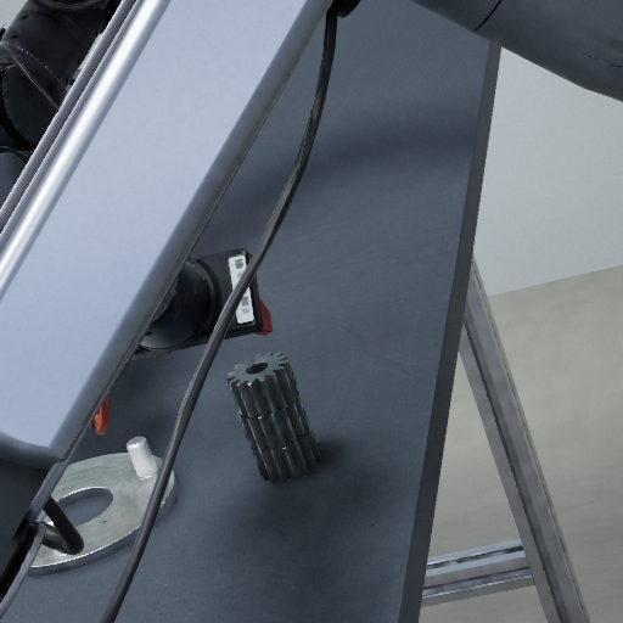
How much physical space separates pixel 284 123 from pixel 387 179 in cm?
23.1

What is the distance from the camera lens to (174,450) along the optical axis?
0.971 metres

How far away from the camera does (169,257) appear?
3.416 feet

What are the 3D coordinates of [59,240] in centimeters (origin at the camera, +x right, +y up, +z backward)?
(-11.1, 3.1, -102.9)

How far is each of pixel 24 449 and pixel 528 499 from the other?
159.2 centimetres

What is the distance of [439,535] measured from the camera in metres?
3.214

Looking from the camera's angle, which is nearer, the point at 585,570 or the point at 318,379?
the point at 318,379

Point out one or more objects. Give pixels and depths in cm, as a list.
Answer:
- metal gear (273, 462): 155.0 cm

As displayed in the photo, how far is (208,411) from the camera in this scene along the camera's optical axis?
1.680 metres

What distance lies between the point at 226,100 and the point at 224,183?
0.122ft

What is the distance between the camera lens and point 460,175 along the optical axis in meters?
1.925

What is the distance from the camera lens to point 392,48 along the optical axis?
2.265 m

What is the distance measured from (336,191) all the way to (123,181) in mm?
948

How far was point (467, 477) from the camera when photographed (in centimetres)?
333.2

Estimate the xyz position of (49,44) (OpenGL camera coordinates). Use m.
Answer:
(-0.195, 0.199, -1.745)

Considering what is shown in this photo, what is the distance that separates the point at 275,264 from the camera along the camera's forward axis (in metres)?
1.881

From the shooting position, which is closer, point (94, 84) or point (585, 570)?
point (94, 84)

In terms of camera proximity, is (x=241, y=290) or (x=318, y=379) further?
(x=318, y=379)
